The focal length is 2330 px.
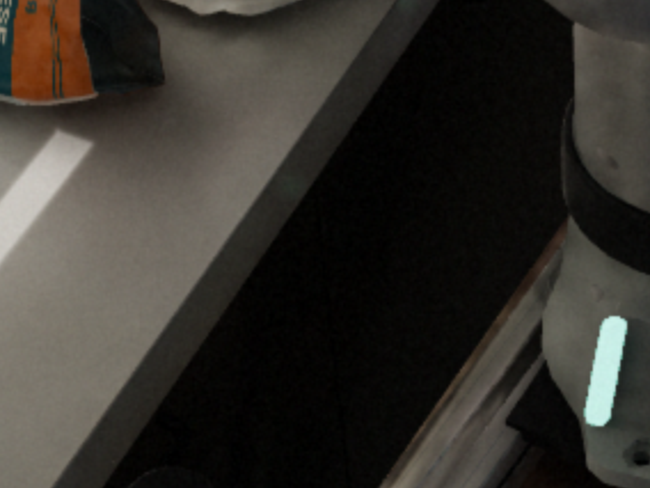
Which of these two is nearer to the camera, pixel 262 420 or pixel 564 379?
pixel 564 379

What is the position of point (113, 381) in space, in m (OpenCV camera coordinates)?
(-0.100, 0.065, 1.105)

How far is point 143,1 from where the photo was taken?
127.9 centimetres

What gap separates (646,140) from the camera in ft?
3.073

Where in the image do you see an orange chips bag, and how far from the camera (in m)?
[17,44], 1.187 m

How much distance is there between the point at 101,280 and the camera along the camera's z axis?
114.7cm

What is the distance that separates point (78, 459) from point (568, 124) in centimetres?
27.6

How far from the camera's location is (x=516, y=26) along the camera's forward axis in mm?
1525

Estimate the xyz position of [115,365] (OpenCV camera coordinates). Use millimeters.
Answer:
(-100, 58, 1111)

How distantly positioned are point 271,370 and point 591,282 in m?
0.342

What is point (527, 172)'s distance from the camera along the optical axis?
1.648m

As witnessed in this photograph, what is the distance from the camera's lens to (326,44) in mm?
1246

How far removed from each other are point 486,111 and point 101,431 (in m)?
0.509

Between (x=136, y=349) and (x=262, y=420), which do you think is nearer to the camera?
(x=136, y=349)

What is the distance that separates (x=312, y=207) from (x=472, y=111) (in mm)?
231

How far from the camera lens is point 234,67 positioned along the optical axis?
1239 millimetres

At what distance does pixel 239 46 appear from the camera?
4.099 ft
